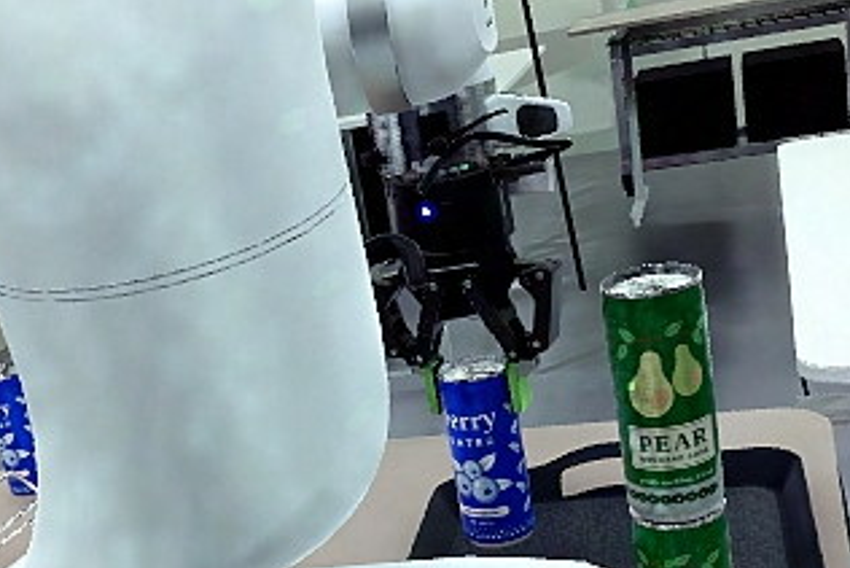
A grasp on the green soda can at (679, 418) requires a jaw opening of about 2.0 inches.
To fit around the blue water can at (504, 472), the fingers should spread 2.1 inches.
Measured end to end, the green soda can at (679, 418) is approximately 5.5 inches.
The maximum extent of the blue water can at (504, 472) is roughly 5.5 inches.
